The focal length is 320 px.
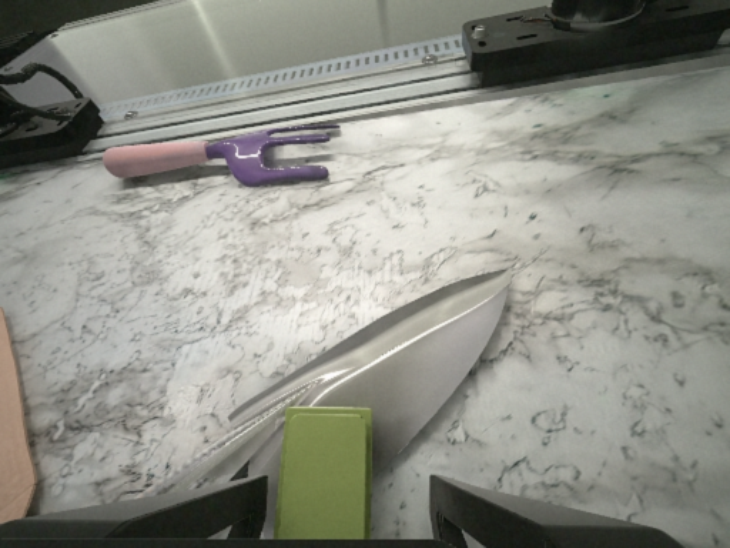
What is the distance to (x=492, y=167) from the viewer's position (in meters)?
0.23

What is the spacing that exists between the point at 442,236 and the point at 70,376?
240 millimetres

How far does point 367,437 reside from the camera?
0.383 feet

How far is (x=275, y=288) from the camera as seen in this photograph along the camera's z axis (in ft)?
0.66

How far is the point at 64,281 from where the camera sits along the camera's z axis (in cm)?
24.2

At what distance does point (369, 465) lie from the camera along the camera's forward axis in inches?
4.47

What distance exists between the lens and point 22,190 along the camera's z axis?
336mm

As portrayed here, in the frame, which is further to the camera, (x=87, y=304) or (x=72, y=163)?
(x=72, y=163)

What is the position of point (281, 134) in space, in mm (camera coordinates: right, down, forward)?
(-79, -131, 306)

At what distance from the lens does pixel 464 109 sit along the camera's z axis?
10.90 inches

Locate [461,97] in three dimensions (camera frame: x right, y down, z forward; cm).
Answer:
(8.5, -15.6, 28.7)

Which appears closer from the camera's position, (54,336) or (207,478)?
(207,478)

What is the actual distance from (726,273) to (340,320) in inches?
7.63

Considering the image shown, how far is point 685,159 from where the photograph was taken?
20.4 cm

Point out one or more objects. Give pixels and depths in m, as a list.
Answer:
- purple garden fork [247, 156]: 0.266 m
- small green block [305, 510]: 0.104 m

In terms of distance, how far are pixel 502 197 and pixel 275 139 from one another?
0.18 metres

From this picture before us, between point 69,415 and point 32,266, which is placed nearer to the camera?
point 69,415

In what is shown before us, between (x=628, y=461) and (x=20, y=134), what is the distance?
0.56 metres
